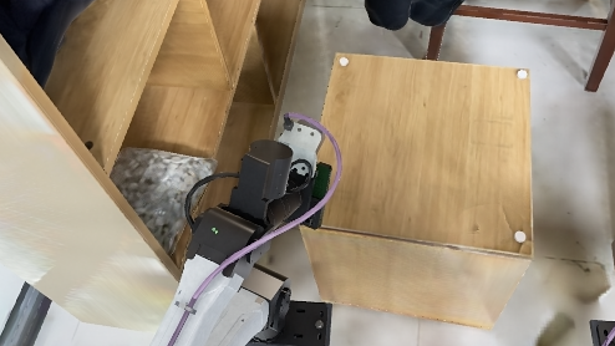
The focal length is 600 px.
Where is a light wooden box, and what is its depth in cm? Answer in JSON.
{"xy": [447, 126], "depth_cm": 111.8}
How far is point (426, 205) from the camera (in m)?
1.033
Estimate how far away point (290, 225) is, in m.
0.709
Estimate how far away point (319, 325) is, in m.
0.976
